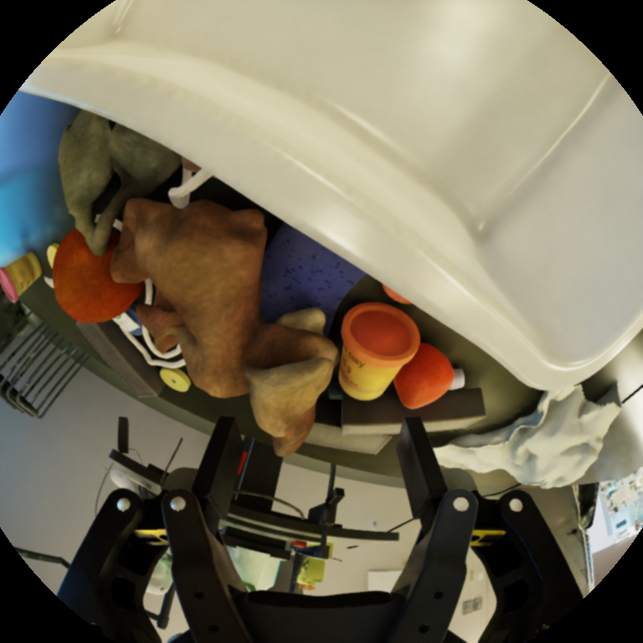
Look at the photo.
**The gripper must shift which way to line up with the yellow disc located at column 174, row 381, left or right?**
left

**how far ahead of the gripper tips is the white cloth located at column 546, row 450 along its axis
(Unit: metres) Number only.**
0.041

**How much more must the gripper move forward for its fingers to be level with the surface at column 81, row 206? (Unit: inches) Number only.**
2.0

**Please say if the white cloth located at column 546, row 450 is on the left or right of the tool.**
right

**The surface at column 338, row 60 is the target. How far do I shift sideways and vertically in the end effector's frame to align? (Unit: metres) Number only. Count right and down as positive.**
(0.010, -0.172)

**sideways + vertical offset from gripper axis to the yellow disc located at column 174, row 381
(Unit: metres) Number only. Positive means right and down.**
(-0.172, 0.090)

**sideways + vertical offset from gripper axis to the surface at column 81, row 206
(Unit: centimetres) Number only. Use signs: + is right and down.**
(-15.7, -10.9)

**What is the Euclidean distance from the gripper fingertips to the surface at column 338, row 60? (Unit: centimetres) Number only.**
18.1

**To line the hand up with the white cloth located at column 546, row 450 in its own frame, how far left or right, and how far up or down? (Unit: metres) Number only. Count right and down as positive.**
(0.263, 0.135)

